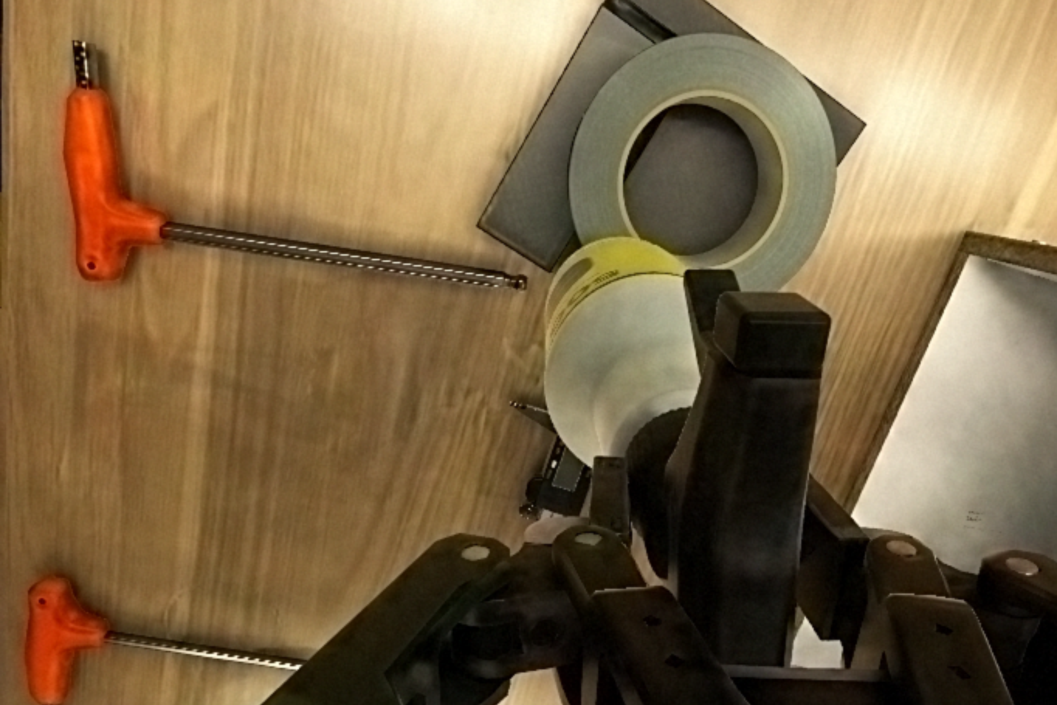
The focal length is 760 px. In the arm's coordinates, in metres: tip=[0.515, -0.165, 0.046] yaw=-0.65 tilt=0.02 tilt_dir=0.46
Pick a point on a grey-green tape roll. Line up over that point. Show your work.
Grey-green tape roll: at (743, 67)
Spot straight below the gripper: (689, 486)
Offset right in the image ≈ 0.049 m
Offset up in the image ≈ 0.113 m
Image right, in the arm's axes = (cos(yaw), sin(yaw)) = (cos(-0.65), sin(-0.65)) = (0.796, -0.605)
Image up, in the arm's axes = (-sin(yaw), cos(yaw)) = (0.605, 0.796)
Move = offset right × image right + offset up × image up = 0.049 × (0.796, -0.605) + 0.113 × (0.605, 0.796) = (0.107, 0.060) m
Goal = tip + move = (0.515, -0.165) + (0.107, 0.060) = (0.622, -0.105) m
Distance to move = √(0.107² + 0.060²) = 0.123 m
Lined up before the move (within 0.02 m)? 0.123 ≥ 0.02, so no
